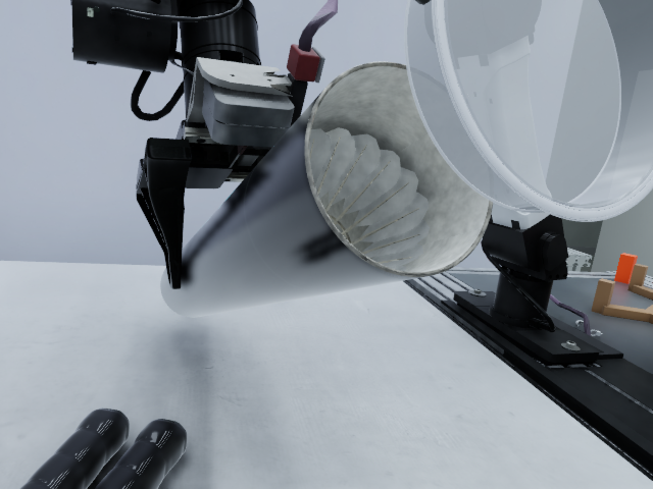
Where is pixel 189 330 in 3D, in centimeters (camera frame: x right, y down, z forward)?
(-14.7, 9.2, 50.3)

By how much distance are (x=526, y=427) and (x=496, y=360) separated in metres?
0.127

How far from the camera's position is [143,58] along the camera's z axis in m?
0.317

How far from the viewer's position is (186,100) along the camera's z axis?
13.03 inches

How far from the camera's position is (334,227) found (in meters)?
0.127

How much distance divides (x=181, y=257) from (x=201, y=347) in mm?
168

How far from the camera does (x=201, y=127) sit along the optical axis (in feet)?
0.951

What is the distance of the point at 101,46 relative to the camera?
0.989ft

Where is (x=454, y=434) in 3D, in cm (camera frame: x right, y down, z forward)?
(10.1, 15.0, 36.9)

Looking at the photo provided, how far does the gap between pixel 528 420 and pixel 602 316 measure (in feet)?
1.282

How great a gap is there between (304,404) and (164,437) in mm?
127

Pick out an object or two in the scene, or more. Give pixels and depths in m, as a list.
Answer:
- orange stand (607, 286): 0.705 m
- black badminton racket (144, 468): 0.265 m

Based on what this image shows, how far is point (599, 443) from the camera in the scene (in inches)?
14.86

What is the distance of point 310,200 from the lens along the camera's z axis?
0.129m

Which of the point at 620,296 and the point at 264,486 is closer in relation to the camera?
the point at 264,486

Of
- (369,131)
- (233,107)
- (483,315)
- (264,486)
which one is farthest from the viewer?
(483,315)

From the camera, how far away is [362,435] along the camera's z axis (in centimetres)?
35.5

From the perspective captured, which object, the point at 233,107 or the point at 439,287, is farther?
the point at 439,287
